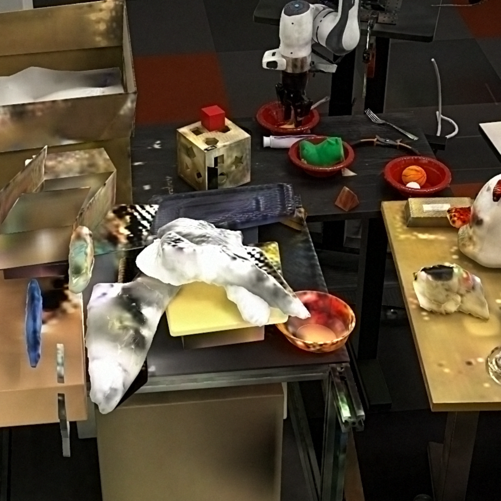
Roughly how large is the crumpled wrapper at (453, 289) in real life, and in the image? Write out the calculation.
Actual span ≈ 16.1 cm
Edges: (413, 284), (484, 294)
Span in the image = √((484 - 413)² + (294 - 284)²) = 72 px
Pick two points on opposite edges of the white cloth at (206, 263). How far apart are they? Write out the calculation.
Actual span ≈ 32.3 cm
Edges: (146, 248), (289, 285)
Span in the image = √((289 - 146)² + (285 - 248)²) = 148 px
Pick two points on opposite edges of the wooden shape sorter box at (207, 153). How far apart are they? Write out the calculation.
Actual span ≈ 20.0 cm
Edges: (177, 155), (250, 152)
Span in the image = √((250 - 177)² + (155 - 152)²) = 73 px
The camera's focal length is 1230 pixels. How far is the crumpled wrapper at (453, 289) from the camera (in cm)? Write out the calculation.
Distance from the camera = focal length · actual span / span in the image = 1230 · 16.1 / 72 = 275.0 cm
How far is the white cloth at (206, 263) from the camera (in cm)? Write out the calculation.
Distance from the camera = focal length · actual span / span in the image = 1230 · 32.3 / 148 = 268.4 cm
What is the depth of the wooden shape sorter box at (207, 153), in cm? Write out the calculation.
Distance from the camera = focal length · actual span / span in the image = 1230 · 20.0 / 73 = 337.0 cm
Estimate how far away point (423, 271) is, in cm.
276.3
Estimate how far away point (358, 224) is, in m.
4.410
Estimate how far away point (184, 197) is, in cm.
303.3
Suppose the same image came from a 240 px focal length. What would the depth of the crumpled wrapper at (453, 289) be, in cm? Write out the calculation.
Distance from the camera = focal length · actual span / span in the image = 240 · 16.1 / 72 = 53.7 cm
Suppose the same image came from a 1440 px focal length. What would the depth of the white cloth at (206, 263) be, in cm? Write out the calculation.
Distance from the camera = focal length · actual span / span in the image = 1440 · 32.3 / 148 = 314.3 cm
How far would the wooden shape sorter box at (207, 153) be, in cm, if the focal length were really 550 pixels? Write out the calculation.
Distance from the camera = focal length · actual span / span in the image = 550 · 20.0 / 73 = 150.7 cm
